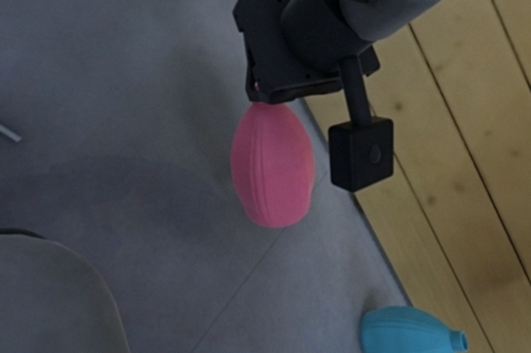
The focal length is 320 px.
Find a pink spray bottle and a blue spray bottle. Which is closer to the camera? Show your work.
Pink spray bottle: pixel (282, 152), depth ≈ 29.6 cm
Blue spray bottle: pixel (404, 351), depth ≈ 44.1 cm
Comparison: 29.6 < 44.1
Answer: pink spray bottle
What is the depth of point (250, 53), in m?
0.256
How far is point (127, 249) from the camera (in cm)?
29.2
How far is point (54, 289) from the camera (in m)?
0.092
